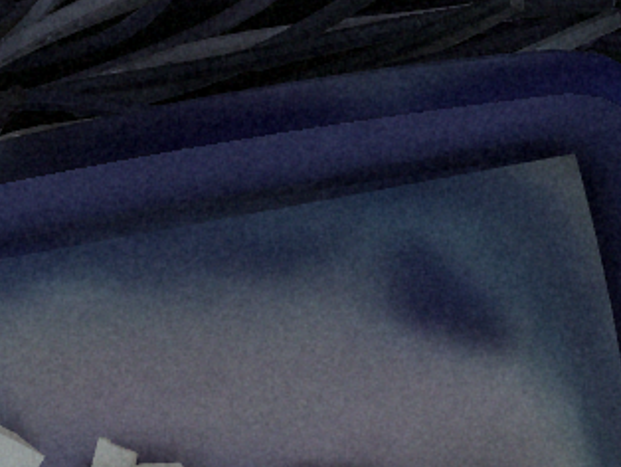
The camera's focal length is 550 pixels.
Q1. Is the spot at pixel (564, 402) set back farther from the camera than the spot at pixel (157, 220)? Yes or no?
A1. No.

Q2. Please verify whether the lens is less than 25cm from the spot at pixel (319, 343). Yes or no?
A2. Yes.

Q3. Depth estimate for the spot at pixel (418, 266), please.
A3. 11.7cm.

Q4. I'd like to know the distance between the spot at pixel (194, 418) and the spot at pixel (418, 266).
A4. 5.9cm.

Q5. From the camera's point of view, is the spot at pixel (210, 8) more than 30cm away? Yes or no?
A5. No.

